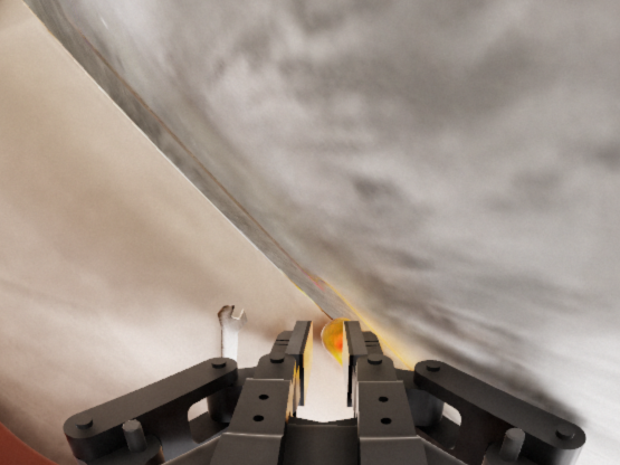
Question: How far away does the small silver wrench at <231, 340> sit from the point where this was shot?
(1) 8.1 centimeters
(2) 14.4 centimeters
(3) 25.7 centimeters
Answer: (2) 14.4 centimeters

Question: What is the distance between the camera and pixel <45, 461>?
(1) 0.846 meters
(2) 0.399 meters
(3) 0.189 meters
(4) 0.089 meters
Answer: (4) 0.089 meters

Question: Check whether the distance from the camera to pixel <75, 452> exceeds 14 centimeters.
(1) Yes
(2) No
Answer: (2) No

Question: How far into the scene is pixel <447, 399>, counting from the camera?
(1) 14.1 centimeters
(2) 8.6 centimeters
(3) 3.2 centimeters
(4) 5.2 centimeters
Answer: (2) 8.6 centimeters

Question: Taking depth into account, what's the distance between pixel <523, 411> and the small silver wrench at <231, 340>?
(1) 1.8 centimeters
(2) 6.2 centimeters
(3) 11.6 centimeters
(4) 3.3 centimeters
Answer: (3) 11.6 centimeters

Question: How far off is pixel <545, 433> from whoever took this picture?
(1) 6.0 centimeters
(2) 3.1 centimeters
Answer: (1) 6.0 centimeters

